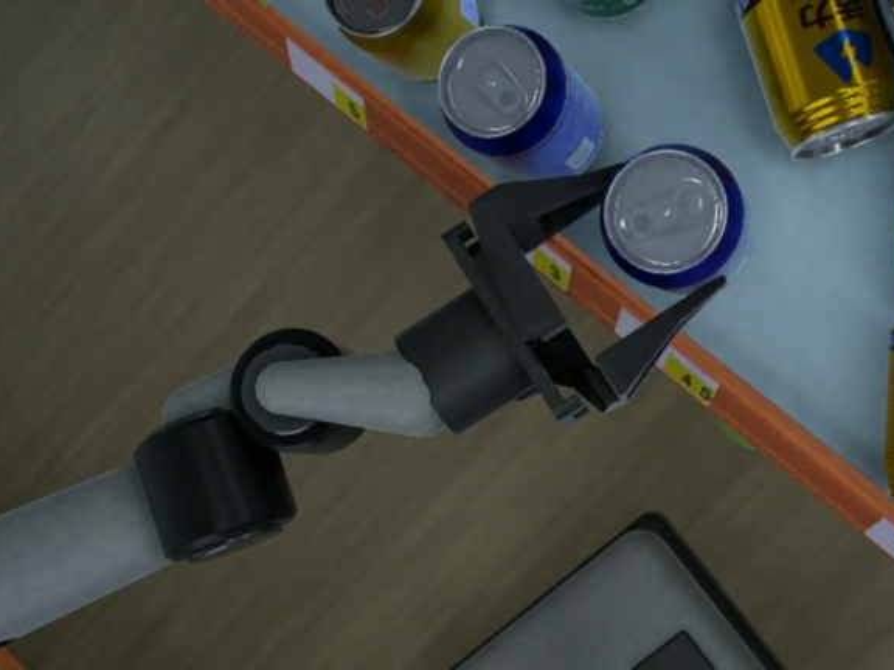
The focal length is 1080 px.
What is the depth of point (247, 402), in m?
0.491
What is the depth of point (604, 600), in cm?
139.0
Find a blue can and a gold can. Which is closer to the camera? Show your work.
Blue can: at (668, 199), depth ~ 47.1 cm
Gold can: at (815, 70), depth ~ 53.0 cm
Comparison: 47.1 < 53.0
Answer: blue can
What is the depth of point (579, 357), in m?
0.525
